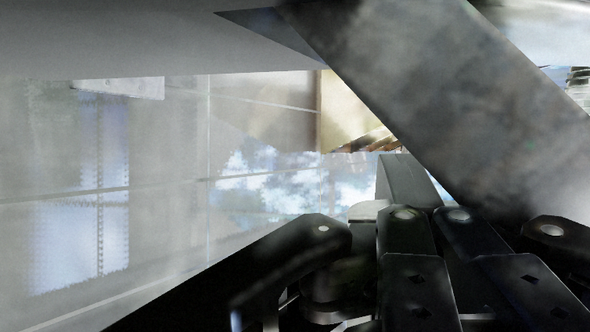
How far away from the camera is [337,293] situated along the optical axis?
11.7 centimetres

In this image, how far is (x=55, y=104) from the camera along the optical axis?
17.42 inches

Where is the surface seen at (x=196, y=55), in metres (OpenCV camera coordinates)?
(-0.042, -0.047, 0.231)

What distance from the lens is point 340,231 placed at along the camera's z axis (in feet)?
0.378

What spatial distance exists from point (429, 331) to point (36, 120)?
41.5 cm

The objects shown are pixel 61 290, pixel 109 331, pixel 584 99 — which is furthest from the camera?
pixel 584 99

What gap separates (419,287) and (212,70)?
0.210 metres

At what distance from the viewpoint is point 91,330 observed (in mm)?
487

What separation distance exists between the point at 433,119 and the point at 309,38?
0.129 ft

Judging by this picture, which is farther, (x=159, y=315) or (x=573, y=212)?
(x=573, y=212)

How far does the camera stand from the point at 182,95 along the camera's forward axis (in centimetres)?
60.7

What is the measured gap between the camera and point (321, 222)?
0.119 meters

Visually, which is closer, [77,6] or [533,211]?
[533,211]

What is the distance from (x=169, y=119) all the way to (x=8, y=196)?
21.0 cm

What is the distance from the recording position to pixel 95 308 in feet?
1.610

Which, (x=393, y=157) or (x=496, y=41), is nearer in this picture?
(x=496, y=41)

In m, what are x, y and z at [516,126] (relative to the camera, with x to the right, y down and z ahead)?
(0.052, -0.009, 0.126)

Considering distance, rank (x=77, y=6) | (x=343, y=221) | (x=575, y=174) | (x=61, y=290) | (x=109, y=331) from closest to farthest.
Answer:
(x=109, y=331) → (x=575, y=174) → (x=77, y=6) → (x=61, y=290) → (x=343, y=221)

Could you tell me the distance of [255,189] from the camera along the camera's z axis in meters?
0.781

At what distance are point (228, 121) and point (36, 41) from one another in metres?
0.500

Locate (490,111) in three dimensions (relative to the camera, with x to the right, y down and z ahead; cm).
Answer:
(4.6, -1.3, 12.8)

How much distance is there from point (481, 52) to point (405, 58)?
0.059 ft

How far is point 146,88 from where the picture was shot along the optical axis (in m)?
0.540
